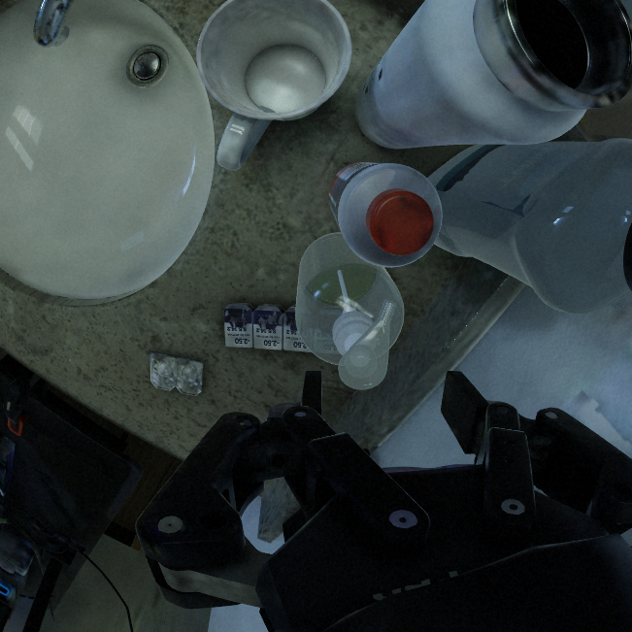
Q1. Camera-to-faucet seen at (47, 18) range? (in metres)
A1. About 0.184m.

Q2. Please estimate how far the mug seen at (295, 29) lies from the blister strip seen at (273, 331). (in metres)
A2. ~0.269m

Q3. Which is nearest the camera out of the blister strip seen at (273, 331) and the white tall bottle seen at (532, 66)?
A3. Looks like the white tall bottle.

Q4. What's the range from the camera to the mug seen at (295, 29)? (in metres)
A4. Its depth is about 0.228m.

